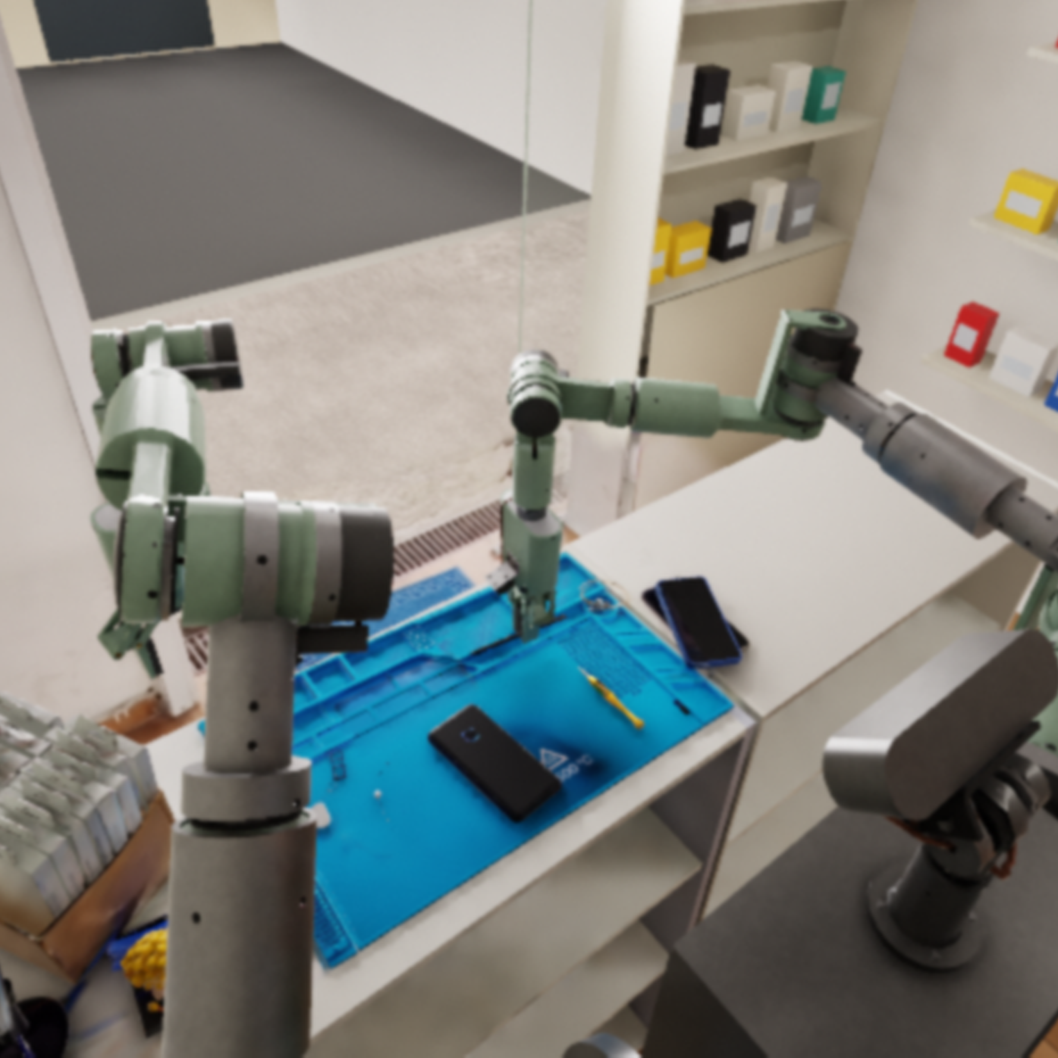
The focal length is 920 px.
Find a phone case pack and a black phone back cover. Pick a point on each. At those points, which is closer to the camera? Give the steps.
Phone case pack: at (117, 829), depth ≈ 85.0 cm
Black phone back cover: at (513, 786), depth ≈ 105.1 cm
Compare the depths: 85.0 < 105.1
Closer: phone case pack
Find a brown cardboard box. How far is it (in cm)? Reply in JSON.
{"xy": [96, 929], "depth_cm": 86.1}
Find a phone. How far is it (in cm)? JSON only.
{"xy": [711, 633], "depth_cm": 125.1}
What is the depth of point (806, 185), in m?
2.67
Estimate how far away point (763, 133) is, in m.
2.42
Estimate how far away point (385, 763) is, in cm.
107.7
